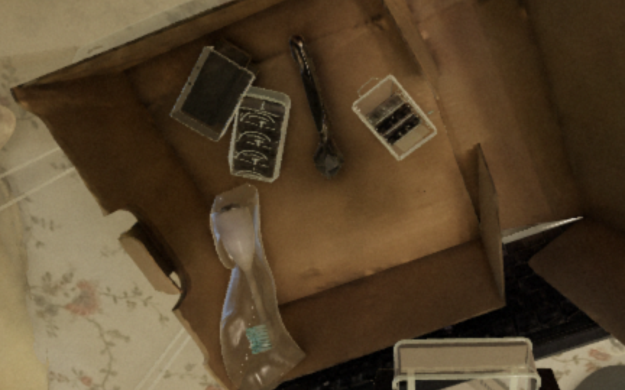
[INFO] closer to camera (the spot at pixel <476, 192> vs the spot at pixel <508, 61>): the spot at pixel <508, 61>
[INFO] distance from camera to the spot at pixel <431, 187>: 0.407 meters
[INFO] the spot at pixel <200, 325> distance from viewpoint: 0.414 meters
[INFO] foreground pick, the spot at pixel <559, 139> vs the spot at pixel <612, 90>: the spot at pixel <612, 90>
